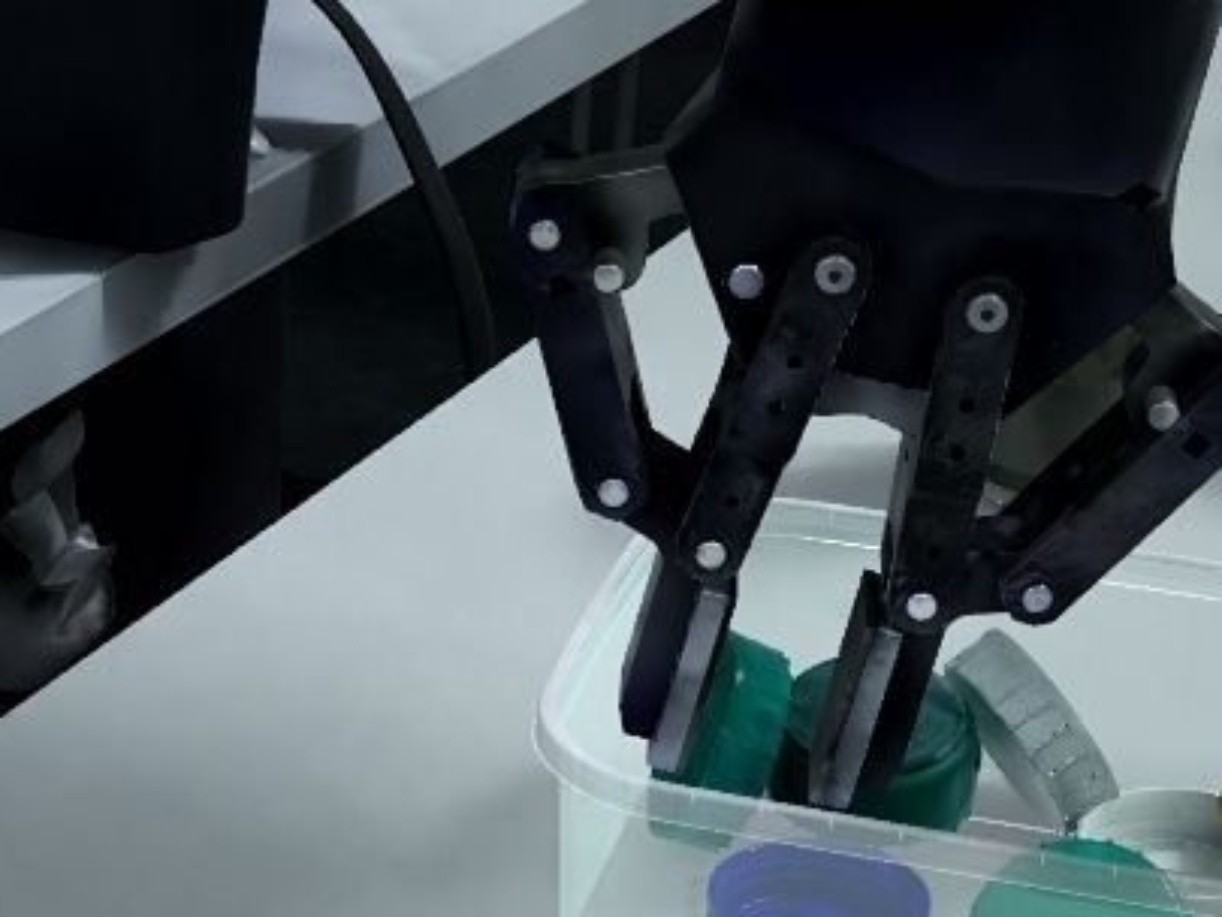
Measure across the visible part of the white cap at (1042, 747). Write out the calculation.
True size ≈ 3.7 cm
Endpoints: (968, 648), (1087, 808)
Size in the image = √((1087 − 968)² + (808 − 648)²) = 199 px
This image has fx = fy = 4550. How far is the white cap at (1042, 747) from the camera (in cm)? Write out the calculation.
Depth = focal length × true size ÷ size in the image = 4550 × 3.7 ÷ 199 = 84.6 cm
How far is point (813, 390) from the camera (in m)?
0.74
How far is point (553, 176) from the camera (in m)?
0.74
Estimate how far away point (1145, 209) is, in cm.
73.3
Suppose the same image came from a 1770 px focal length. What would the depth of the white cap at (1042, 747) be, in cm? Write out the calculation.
Depth = focal length × true size ÷ size in the image = 1770 × 3.7 ÷ 199 = 32.9 cm
